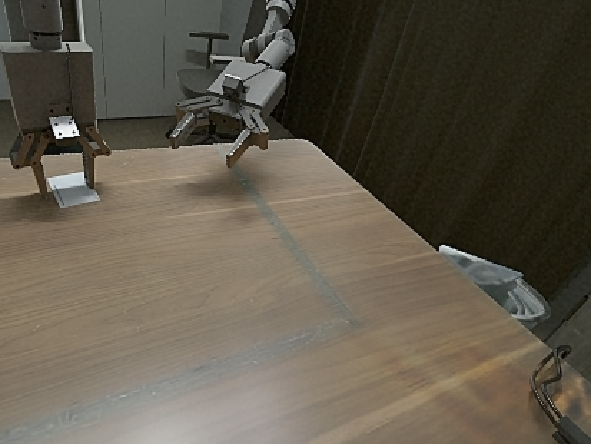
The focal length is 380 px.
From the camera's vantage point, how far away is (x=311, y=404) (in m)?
0.374

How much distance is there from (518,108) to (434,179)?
0.494 metres

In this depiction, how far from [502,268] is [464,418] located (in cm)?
119.6

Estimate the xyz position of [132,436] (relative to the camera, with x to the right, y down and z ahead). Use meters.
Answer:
(-0.137, 0.175, 0.312)

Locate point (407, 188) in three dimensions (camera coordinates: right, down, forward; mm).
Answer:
(562, -185, 2097)

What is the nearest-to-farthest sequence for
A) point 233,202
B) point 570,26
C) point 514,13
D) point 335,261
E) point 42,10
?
point 42,10
point 335,261
point 233,202
point 570,26
point 514,13

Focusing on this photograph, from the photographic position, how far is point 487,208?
1.755 meters

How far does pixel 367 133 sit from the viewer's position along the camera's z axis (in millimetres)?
2299

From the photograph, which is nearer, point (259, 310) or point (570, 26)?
point (259, 310)

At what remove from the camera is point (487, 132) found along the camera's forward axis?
170.3 centimetres

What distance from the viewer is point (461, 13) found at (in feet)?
5.584

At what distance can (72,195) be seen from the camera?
1.741 feet

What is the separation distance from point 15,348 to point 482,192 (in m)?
1.764

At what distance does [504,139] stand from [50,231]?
1.650 metres

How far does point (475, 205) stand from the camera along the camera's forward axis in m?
1.779

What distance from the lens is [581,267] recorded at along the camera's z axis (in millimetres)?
1538

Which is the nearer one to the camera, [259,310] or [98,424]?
[98,424]
